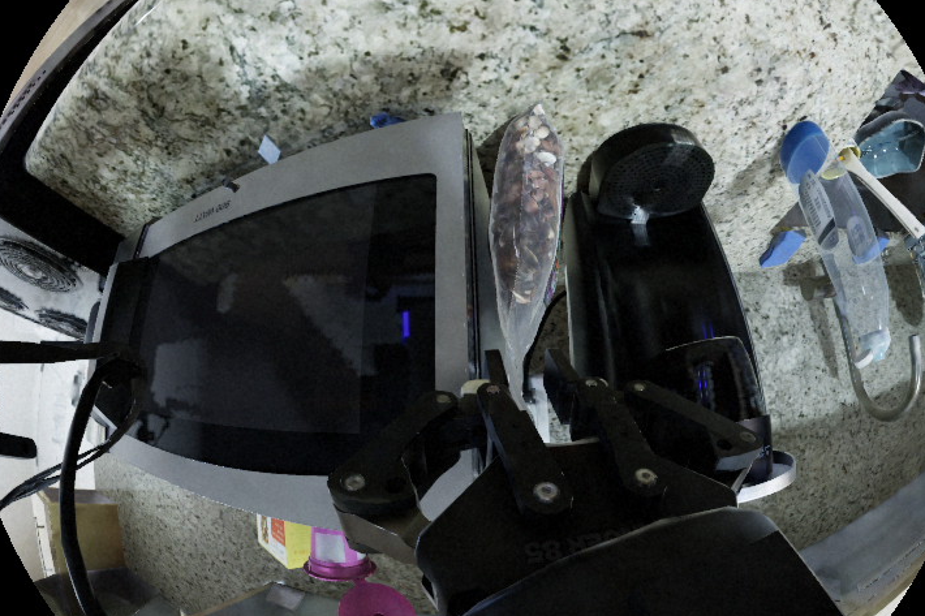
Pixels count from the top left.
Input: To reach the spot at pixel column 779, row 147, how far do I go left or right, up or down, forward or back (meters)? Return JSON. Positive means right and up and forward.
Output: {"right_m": 0.312, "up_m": 0.174, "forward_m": 0.115}
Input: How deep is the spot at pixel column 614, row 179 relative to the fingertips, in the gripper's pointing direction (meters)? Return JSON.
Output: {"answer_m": 0.146}
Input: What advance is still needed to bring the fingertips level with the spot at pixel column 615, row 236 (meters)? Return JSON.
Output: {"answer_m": 0.190}
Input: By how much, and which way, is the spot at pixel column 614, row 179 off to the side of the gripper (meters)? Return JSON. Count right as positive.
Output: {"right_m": 0.112}
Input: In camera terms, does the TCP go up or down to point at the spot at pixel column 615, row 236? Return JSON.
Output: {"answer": "up"}
